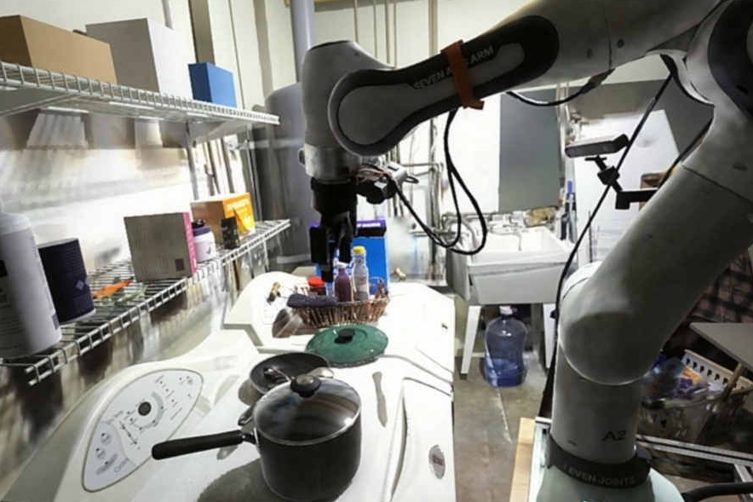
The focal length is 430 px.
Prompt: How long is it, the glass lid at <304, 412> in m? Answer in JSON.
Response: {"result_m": 0.189}

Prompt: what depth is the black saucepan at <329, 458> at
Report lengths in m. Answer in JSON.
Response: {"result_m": 0.702}

